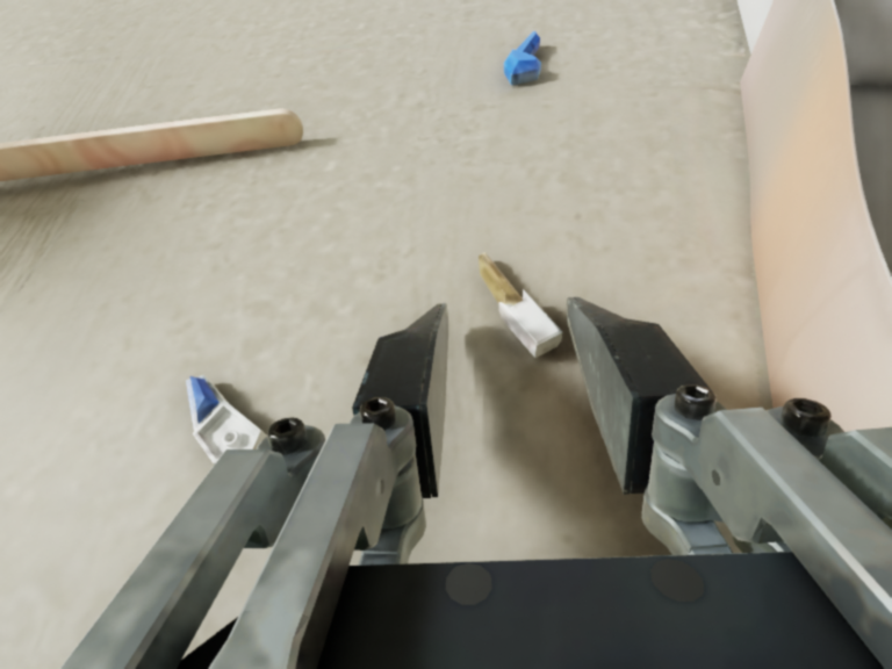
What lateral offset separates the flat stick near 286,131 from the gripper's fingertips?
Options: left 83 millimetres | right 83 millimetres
left 83 millimetres
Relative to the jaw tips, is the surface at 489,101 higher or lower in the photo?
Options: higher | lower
higher
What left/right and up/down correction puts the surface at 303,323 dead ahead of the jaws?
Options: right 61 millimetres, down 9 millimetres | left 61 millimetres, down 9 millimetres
left 61 millimetres, down 9 millimetres
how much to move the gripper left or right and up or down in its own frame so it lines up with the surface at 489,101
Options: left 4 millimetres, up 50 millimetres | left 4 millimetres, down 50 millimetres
left 4 millimetres, up 50 millimetres
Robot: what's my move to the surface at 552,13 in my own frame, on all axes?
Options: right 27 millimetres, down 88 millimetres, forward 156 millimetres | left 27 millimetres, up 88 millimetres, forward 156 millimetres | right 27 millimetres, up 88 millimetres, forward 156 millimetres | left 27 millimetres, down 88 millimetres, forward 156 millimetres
right 27 millimetres, up 88 millimetres, forward 156 millimetres
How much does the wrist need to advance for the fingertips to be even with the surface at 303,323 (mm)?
8 millimetres.
